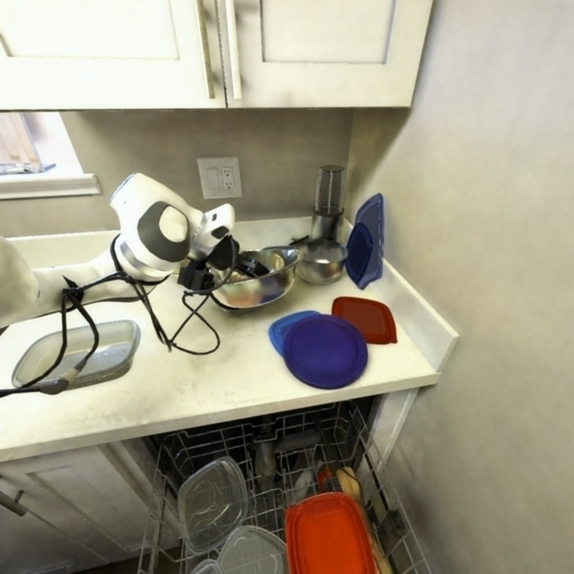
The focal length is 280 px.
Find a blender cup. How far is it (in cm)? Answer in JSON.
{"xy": [329, 188], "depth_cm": 84.4}
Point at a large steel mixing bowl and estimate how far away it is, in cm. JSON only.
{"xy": [268, 282], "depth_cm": 61.1}
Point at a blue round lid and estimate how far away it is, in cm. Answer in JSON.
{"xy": [315, 362], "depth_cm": 58.8}
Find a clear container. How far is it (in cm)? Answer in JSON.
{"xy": [215, 491], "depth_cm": 66.3}
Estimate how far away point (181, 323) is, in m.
0.71
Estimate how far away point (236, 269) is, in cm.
60.7
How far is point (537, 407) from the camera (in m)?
0.40
